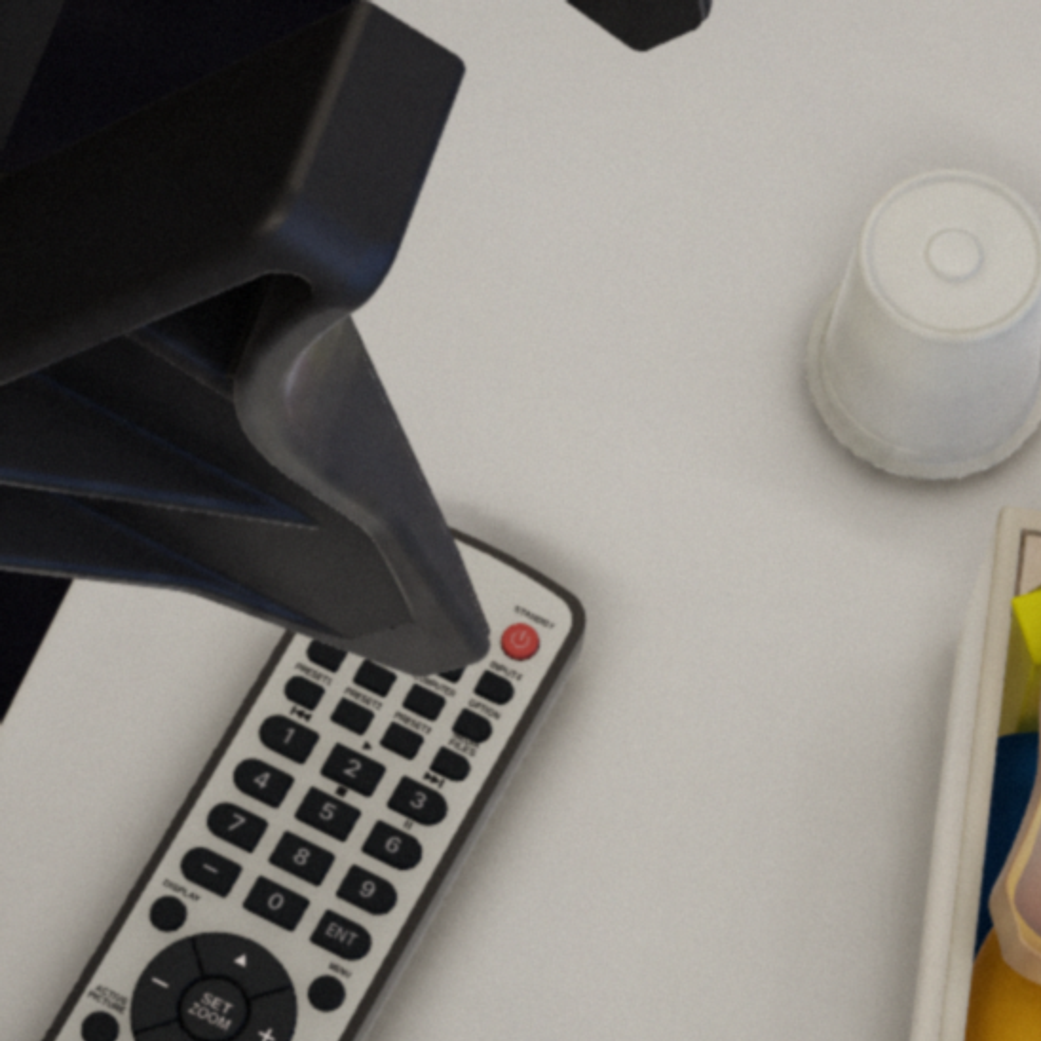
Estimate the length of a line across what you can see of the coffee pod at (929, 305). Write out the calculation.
Actual size ≈ 6.3 cm
Endpoints: (929, 170), (929, 480)
Apparent size = 480 - 170 = 310 px
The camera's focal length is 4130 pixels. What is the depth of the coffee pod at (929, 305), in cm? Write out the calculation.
Depth = focal length · actual size / apparent size = 4130 · 6.3 / 310 = 83.9 cm
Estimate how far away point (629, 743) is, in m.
0.793
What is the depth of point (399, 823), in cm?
76.3
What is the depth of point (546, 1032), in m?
0.771
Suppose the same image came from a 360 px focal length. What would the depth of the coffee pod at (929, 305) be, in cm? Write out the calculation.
Depth = focal length · actual size / apparent size = 360 · 6.3 / 310 = 7.3 cm
